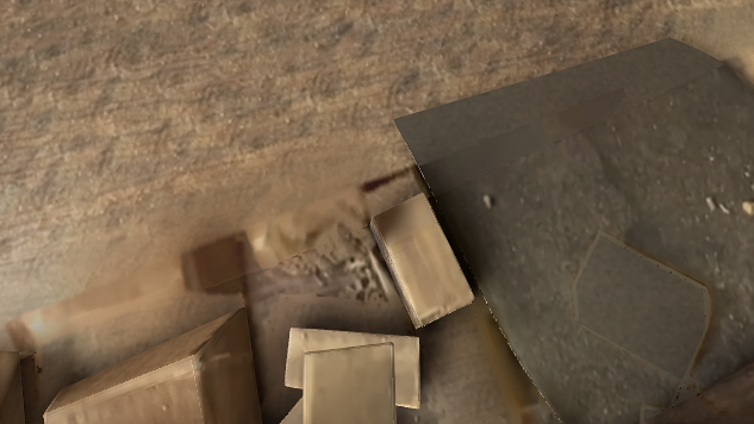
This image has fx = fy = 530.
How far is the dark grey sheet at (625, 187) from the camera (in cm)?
21.2
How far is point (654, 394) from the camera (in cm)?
20.0
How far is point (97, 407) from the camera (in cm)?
18.0
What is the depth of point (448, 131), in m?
0.22
